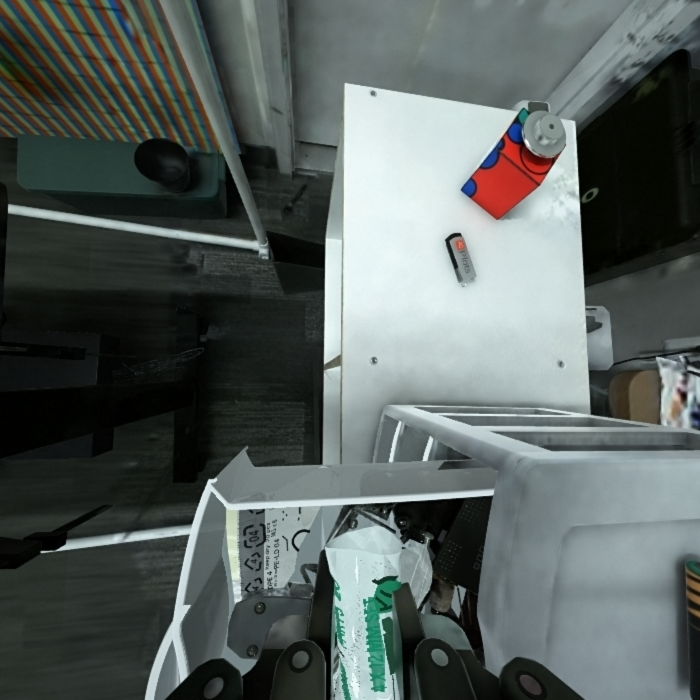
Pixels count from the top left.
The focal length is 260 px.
What's the depth of the metal pulley at (540,130) in this frame? 9.4 inches.
Is distance camera to the toy block at (503,188) smaller than 21 inches? (yes/no) Yes.
nearer the camera? the point at (600,184) or the white printed sheet at (691,397) The white printed sheet at (691,397).
